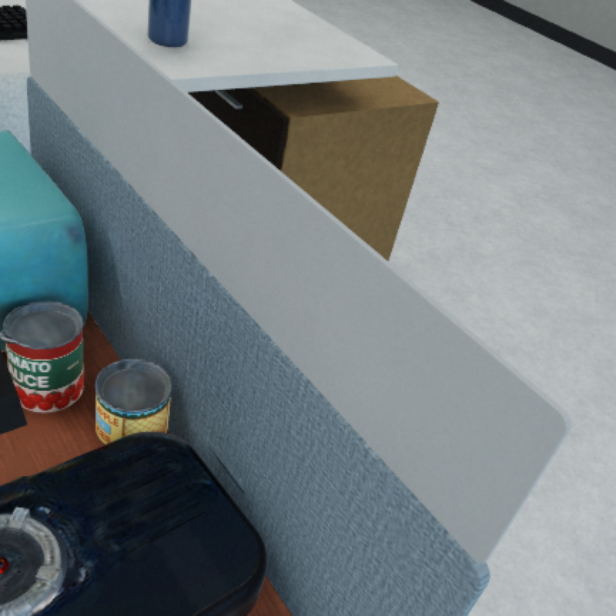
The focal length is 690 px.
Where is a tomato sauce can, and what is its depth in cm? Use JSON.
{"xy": [53, 378], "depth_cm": 61.3}
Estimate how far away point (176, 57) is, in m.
1.311
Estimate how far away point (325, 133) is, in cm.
158.6
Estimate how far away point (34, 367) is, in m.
0.600
